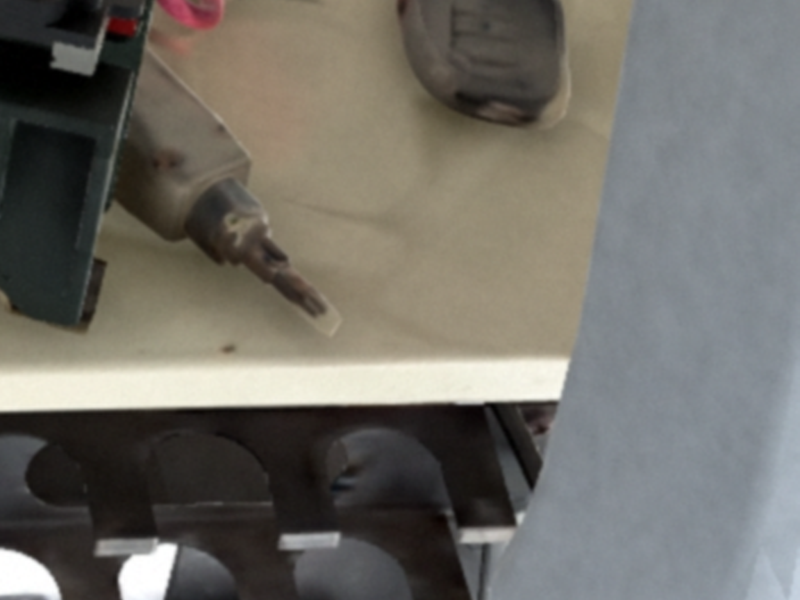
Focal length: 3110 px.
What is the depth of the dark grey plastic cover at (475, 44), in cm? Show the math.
Real size: about 4.3 cm
Edge pixels: (402, 44), (565, 44)
Size in pixels = 565 - 402 = 163 px
Distance = focal length * real size / size in pixels = 3110 * 4.3 / 163 = 82.0 cm
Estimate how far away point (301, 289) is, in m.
0.732
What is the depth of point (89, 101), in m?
0.645
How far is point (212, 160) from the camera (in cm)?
74.4
